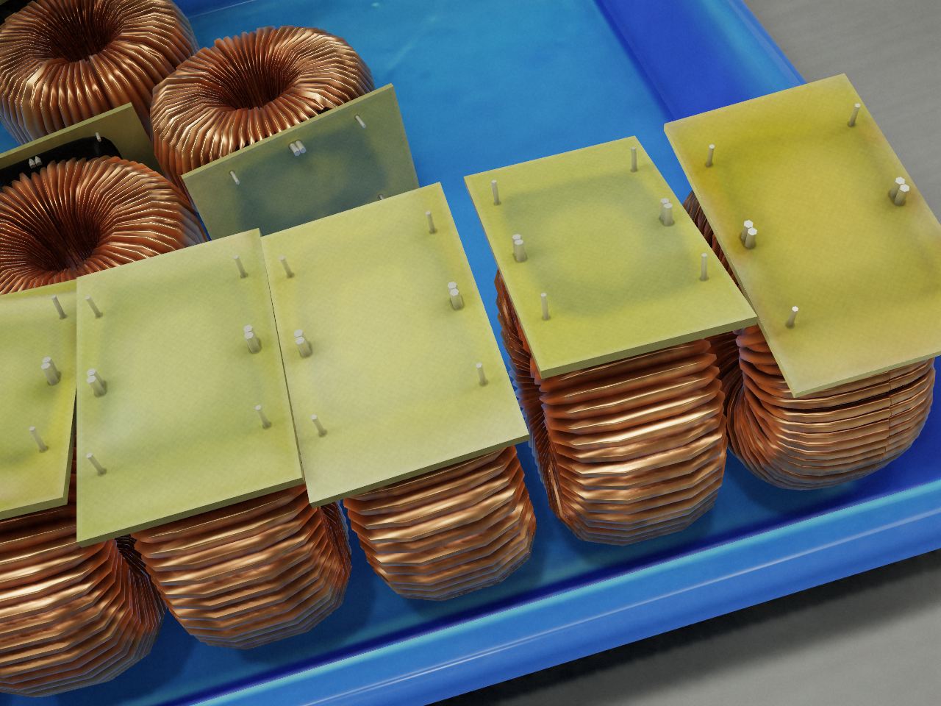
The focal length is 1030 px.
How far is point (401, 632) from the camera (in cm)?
18.0
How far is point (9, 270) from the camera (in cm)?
21.3
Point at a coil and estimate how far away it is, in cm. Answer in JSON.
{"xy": [387, 386], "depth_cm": 14.2}
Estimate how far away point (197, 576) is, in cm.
14.6
